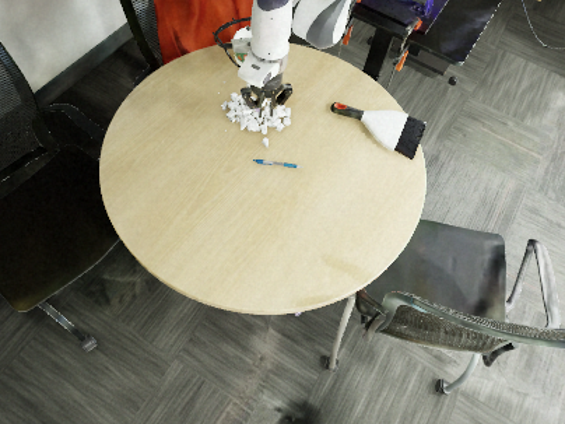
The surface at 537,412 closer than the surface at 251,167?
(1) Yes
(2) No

(2) No

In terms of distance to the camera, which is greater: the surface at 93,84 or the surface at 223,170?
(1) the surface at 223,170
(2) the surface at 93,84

(2) the surface at 93,84

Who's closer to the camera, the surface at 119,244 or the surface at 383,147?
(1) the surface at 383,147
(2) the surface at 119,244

(1) the surface at 383,147

